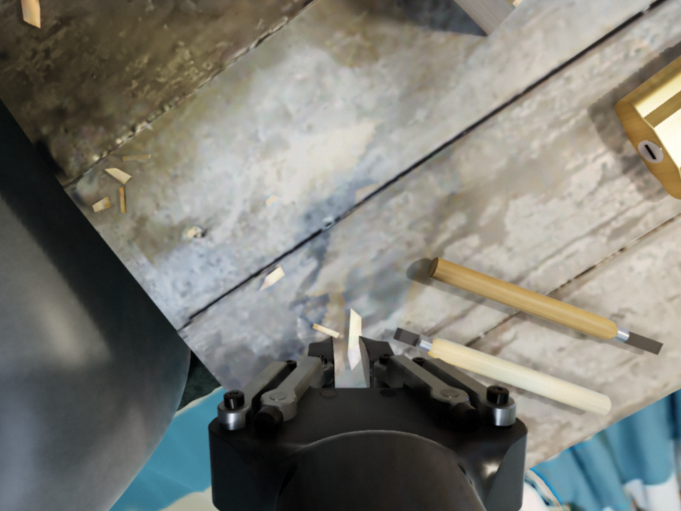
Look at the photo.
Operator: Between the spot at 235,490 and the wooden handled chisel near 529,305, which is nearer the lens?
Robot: the spot at 235,490
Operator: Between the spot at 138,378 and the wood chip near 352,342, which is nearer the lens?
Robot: the wood chip near 352,342
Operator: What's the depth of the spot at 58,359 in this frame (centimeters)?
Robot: ~26.1 centimeters
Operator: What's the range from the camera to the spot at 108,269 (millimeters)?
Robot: ~310 millimeters
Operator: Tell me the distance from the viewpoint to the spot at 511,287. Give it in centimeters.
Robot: ~22.6 centimeters
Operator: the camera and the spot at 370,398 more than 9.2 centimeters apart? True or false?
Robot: true
